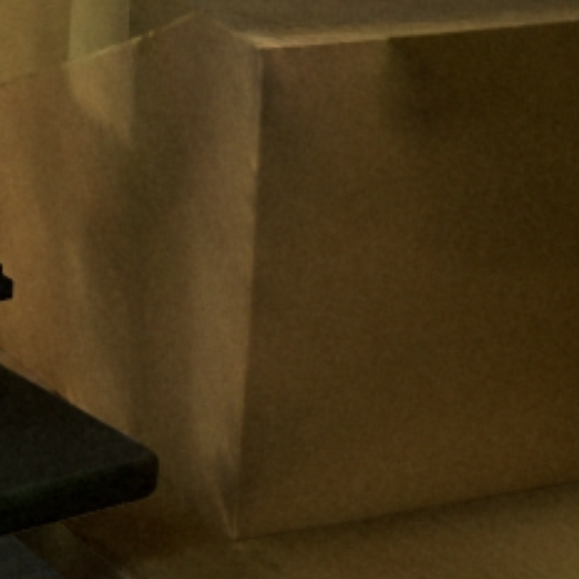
What's the range from the camera to point <359, 219>? The camera is 1.50 m from point <359, 219>.
What is the distance between the camera and point <344, 513>? About 1.56 m from the camera.
Could you estimate how far point <458, 349> is from the camera? Somewhere near 1.56 m.
Judge whether point <485, 115> lies more than 1 m away from the camera. yep
Calculate the distance from point <299, 8> to point <1, 18>. That's roughly 0.26 m.
How far would I have to move to get from point <458, 349> to point <485, 115> in a straight line? It's about 0.12 m.
